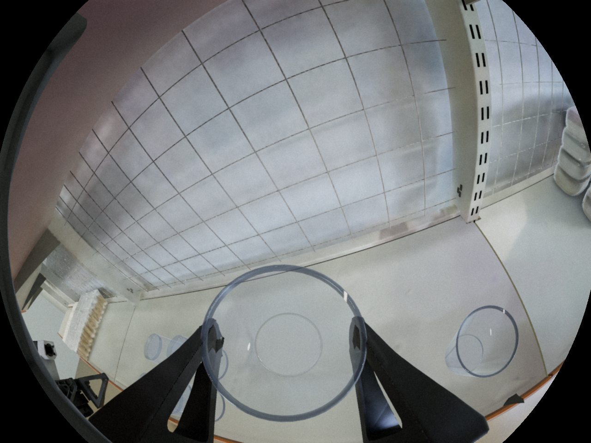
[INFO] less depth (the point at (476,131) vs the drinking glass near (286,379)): The drinking glass near (286,379)
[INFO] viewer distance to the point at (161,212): 0.346m
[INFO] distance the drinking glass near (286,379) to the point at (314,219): 0.274m
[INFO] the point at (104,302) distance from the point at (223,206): 0.860m
